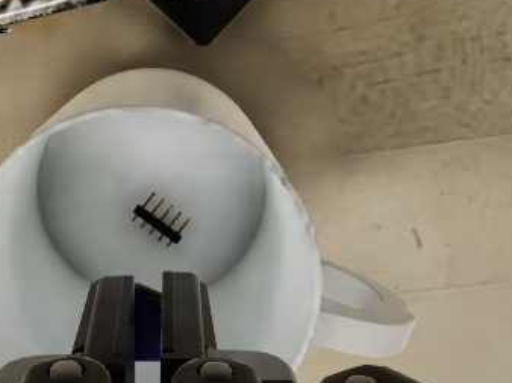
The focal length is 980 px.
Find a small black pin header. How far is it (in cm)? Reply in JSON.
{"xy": [165, 227], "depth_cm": 26.3}
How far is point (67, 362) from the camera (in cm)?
13.0
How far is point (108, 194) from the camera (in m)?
0.265
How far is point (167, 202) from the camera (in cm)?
26.5
